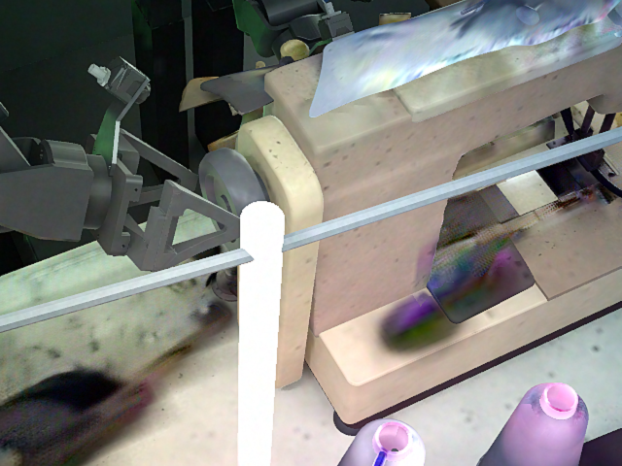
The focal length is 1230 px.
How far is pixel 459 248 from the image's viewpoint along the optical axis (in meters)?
1.200

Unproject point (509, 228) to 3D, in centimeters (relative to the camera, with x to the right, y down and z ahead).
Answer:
(19.8, -0.4, 122.3)

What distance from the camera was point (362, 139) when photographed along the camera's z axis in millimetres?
973

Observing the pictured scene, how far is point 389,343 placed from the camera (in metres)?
1.141

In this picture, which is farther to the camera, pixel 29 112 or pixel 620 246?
pixel 29 112

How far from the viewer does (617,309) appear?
1.303 metres

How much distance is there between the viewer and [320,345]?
1152 mm

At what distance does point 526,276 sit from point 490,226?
0.065 metres

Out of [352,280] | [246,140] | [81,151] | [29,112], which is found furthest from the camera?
[29,112]

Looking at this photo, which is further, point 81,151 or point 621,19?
point 621,19

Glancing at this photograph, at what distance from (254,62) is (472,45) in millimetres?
1204

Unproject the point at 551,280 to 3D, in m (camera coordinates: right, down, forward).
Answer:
(0.233, 0.046, 1.189)

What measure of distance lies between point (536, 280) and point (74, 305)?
696mm

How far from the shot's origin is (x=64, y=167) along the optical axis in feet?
2.912

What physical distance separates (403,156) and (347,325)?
7.91 inches

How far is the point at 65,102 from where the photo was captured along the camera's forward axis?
6.881 feet

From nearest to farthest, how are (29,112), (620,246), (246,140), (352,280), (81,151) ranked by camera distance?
1. (81,151)
2. (246,140)
3. (352,280)
4. (620,246)
5. (29,112)

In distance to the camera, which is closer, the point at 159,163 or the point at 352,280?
the point at 159,163

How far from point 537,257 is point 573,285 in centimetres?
4.5

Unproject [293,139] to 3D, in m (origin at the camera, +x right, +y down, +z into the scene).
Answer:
(-0.014, -0.076, 0.991)

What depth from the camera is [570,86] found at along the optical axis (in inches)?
42.19

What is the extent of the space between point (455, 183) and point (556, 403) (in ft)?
1.205

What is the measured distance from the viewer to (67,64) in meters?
2.149
